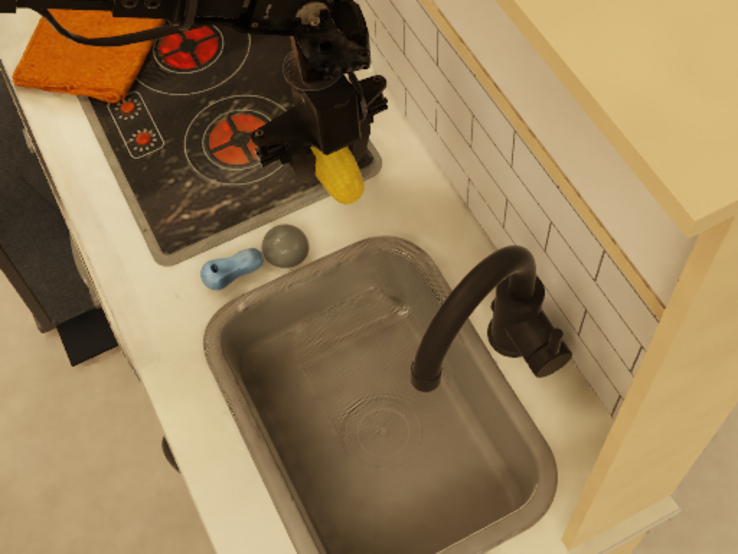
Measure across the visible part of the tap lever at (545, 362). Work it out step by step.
Real size ≈ 2.9 cm
Opposite edges: (535, 376), (563, 342)
Apparent size = √((563 - 535)² + (376 - 342)²) = 44 px
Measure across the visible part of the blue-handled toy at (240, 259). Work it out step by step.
Real size ≈ 8.3 cm
Opposite edges: (200, 272), (308, 239)
Apparent size = √((308 - 200)² + (272 - 239)²) = 113 px
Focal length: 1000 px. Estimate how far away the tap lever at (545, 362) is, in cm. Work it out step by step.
Depth = focal length × real size / apparent size = 1000 × 2.9 / 44 = 65.9 cm
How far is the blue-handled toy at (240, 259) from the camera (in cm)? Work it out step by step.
Depth = focal length × real size / apparent size = 1000 × 8.3 / 113 = 73.5 cm
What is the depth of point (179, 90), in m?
0.826
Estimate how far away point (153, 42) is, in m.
0.853
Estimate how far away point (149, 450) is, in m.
1.396
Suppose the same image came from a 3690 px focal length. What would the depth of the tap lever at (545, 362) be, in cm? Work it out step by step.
Depth = focal length × real size / apparent size = 3690 × 2.9 / 44 = 243.2 cm
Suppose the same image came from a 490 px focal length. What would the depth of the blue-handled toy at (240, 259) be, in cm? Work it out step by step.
Depth = focal length × real size / apparent size = 490 × 8.3 / 113 = 36.0 cm
